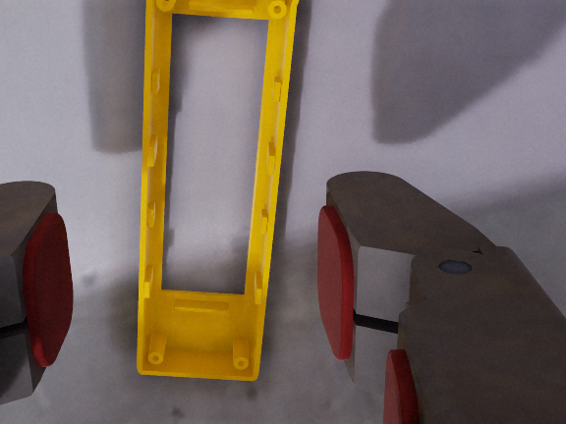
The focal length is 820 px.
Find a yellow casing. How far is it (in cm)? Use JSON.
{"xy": [169, 326], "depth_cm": 27.5}
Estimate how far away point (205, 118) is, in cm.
25.1
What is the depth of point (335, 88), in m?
0.247
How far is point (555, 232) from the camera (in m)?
0.265
